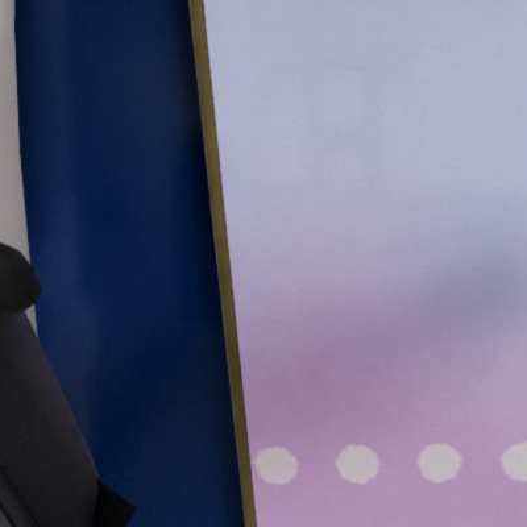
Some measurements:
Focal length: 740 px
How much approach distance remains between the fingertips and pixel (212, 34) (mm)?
~43 mm

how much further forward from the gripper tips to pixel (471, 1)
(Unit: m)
~0.045 m

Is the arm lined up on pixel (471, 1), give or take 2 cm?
no

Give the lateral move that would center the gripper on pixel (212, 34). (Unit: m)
0.033 m to the left

